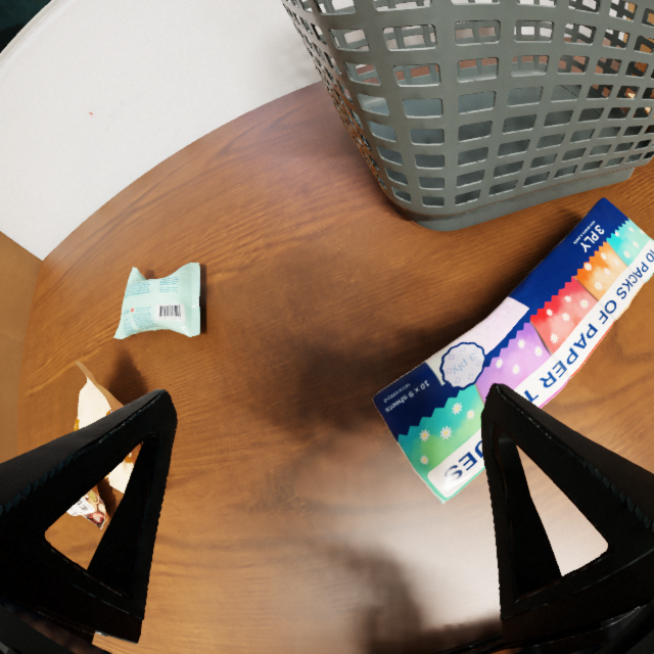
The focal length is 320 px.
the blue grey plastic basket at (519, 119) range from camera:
27.8 cm.
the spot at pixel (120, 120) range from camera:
39.5 cm.
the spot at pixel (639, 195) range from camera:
22.7 cm.
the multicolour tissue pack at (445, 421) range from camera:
16.4 cm.
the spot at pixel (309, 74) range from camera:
44.5 cm.
